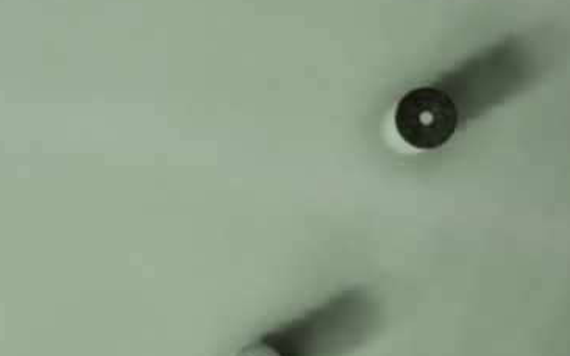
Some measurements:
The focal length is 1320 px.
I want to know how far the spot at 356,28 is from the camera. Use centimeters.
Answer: 18.4 cm.
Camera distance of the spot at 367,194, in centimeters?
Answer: 18.4 cm.
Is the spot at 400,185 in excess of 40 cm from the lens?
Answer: No.
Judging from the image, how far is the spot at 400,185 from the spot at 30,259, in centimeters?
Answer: 5.2 cm.
